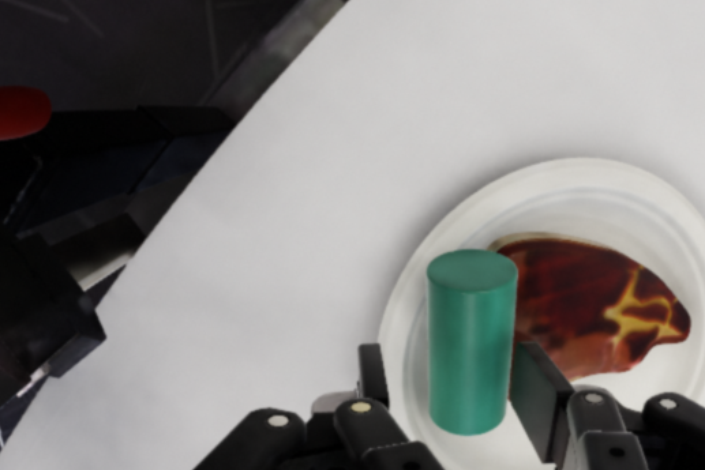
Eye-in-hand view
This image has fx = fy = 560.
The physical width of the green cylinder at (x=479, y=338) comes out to 28 millimeters.
